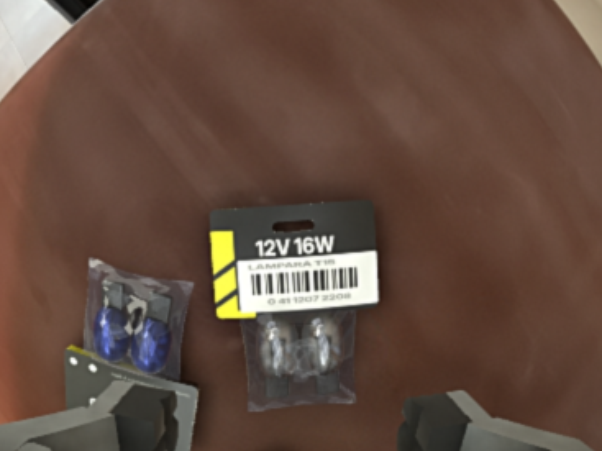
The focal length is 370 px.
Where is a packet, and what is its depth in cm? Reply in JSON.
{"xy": [296, 309], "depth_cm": 12.5}
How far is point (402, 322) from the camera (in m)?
0.133
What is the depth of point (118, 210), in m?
0.138
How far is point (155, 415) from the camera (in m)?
0.061
